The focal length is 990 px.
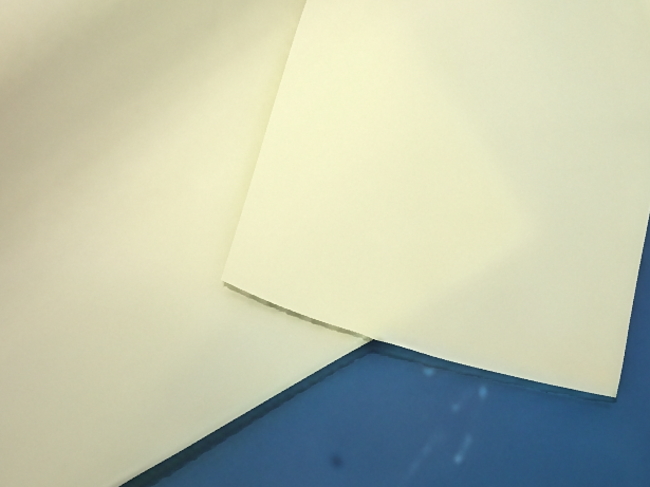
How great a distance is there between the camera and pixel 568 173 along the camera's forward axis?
14.88 inches

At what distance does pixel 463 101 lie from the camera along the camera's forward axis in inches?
15.36

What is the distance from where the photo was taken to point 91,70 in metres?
0.408

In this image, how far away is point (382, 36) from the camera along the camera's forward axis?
40.2cm

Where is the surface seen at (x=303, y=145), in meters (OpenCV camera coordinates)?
(-0.008, -0.038, 0.387)

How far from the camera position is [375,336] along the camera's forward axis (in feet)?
1.176

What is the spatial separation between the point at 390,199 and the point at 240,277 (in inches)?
2.52

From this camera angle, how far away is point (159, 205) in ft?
1.264

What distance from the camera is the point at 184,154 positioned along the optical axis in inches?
15.46

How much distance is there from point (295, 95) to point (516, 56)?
0.299ft

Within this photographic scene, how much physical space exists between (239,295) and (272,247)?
0.071 feet

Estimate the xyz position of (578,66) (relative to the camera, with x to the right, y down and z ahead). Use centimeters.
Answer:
(10.3, -7.2, 39.6)

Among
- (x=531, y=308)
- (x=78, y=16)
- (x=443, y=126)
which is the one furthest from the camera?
(x=78, y=16)

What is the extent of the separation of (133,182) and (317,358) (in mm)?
102

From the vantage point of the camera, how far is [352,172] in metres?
0.381

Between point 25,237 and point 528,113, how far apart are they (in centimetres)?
20.0

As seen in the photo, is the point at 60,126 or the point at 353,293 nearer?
the point at 353,293

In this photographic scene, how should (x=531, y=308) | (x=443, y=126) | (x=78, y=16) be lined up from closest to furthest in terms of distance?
(x=531, y=308) → (x=443, y=126) → (x=78, y=16)

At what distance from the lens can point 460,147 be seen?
1.257ft

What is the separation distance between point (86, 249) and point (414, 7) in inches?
6.46

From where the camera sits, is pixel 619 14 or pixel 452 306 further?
pixel 619 14

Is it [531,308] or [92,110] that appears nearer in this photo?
[531,308]

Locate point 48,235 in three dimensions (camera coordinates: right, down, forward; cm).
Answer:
(-10.5, -0.3, 38.2)
